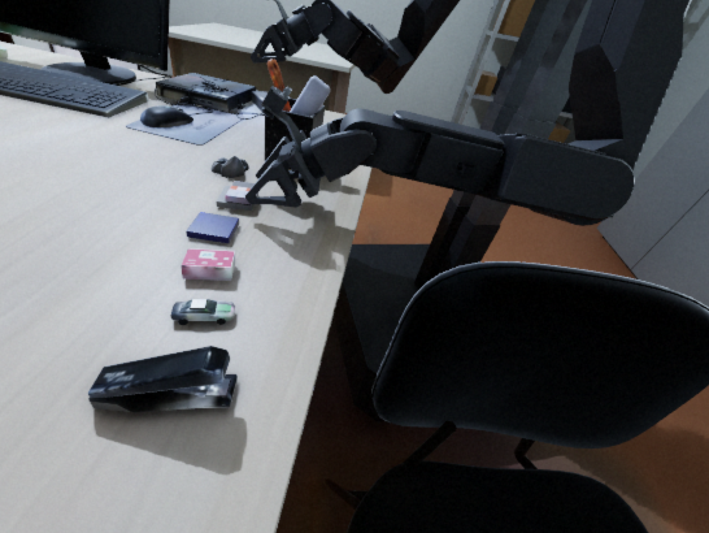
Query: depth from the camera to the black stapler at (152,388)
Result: The camera is 9.3 inches from the black stapler at (152,388).
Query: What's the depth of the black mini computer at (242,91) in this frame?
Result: Its depth is about 33.1 inches.
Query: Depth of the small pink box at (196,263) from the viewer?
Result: About 14.0 inches from the camera.
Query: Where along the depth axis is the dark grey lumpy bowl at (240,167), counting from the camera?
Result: Looks like 21.9 inches.
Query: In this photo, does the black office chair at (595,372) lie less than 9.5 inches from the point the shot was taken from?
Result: no
